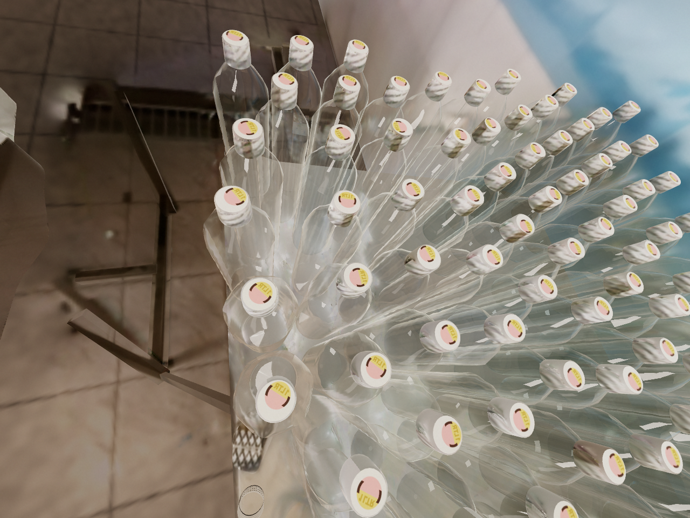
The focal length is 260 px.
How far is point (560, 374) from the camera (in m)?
0.258
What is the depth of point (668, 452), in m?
0.254
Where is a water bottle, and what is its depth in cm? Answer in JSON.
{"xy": [277, 399], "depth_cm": 18.3}
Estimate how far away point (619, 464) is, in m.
0.237
